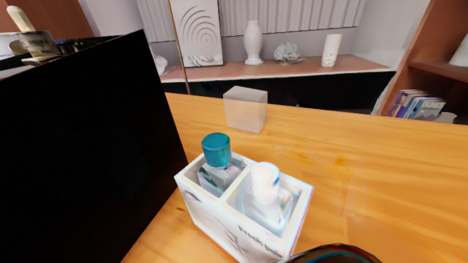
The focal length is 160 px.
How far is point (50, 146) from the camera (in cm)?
12.1
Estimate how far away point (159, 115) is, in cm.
21.7
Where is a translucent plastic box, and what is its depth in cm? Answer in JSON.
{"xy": [239, 101], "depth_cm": 36.4}
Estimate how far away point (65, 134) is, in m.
0.128
